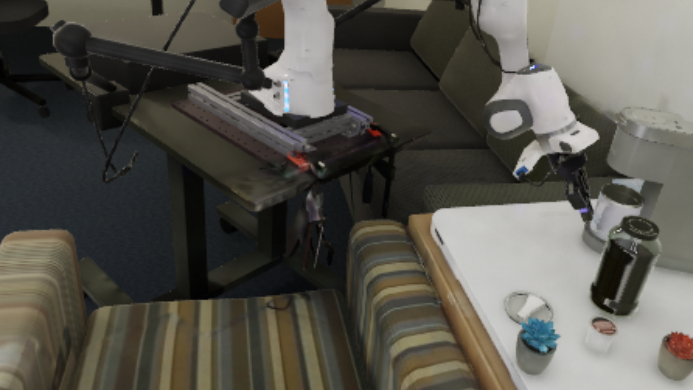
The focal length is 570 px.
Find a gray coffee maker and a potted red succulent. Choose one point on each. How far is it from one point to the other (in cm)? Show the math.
Gray coffee maker: at (645, 146), depth ≈ 108.4 cm
Potted red succulent: at (679, 359), depth ≈ 89.5 cm
Offset in the image plane ≈ 33.9 cm
Depth offset = 108.4 - 89.5 = 18.9 cm
Distance = sqrt(offset in the image plane^2 + depth offset^2) = sqrt(33.9^2 + 18.9^2) = 38.8 cm
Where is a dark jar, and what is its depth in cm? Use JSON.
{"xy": [620, 289], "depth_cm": 100.9}
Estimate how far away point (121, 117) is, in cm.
138.4
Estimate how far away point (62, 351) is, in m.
1.037
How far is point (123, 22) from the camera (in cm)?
171.3
